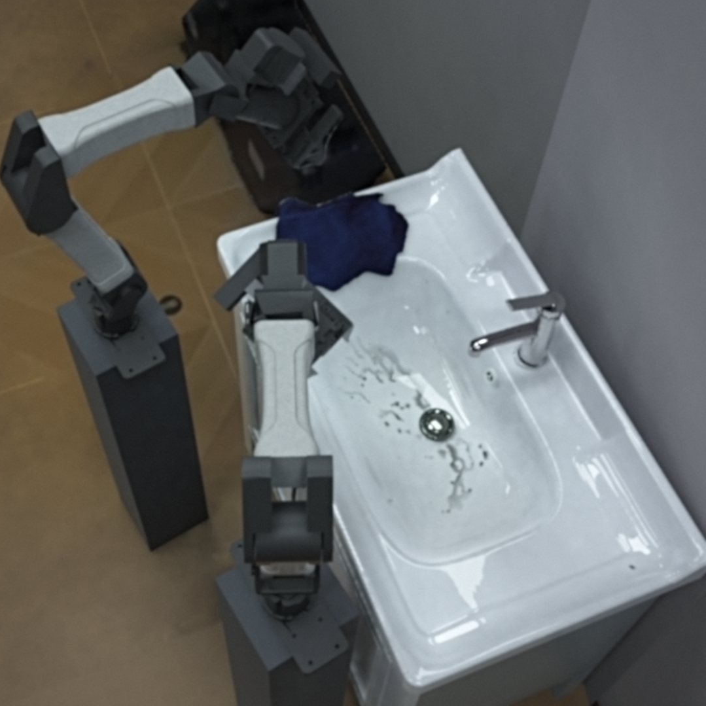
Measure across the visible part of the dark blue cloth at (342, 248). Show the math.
True size: about 15.2 cm
Edges: (338, 196), (346, 284)
Size in the image = sqrt((346 - 338)^2 + (284 - 196)^2) = 88 px
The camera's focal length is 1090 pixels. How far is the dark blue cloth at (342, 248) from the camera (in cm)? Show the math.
Depth = focal length * true size / size in the image = 1090 * 15.2 / 88 = 188.3 cm
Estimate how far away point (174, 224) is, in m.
2.73
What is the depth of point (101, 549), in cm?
227.0
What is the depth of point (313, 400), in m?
1.63
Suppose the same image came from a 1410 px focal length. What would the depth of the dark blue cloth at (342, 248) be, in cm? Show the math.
Depth = focal length * true size / size in the image = 1410 * 15.2 / 88 = 243.5 cm
